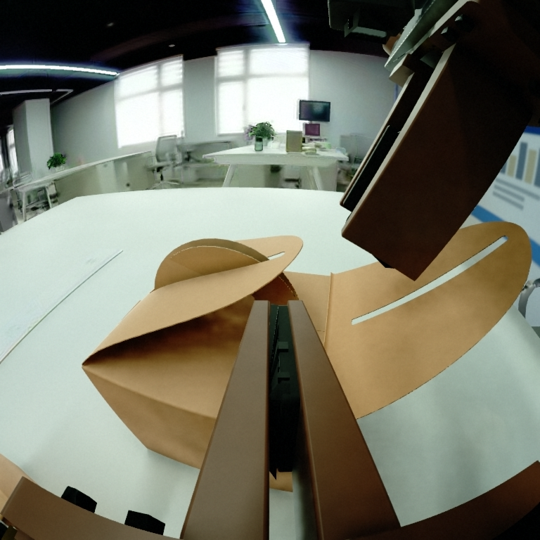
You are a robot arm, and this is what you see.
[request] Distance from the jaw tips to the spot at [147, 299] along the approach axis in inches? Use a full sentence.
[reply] Depth-wise, along the approach, the spot at [147, 299] lies in front of the fingers by 1.2 inches.
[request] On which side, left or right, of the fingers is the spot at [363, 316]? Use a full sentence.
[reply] The spot at [363, 316] is positioned to the gripper's right.
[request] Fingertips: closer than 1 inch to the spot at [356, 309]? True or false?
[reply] False
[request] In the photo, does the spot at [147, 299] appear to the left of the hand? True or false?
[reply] True
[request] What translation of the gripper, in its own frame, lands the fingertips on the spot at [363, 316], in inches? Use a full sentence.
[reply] Measured from the fingertips in the gripper's own frame, the spot at [363, 316] lies 3.5 inches right, 2.9 inches down and 5.9 inches forward.
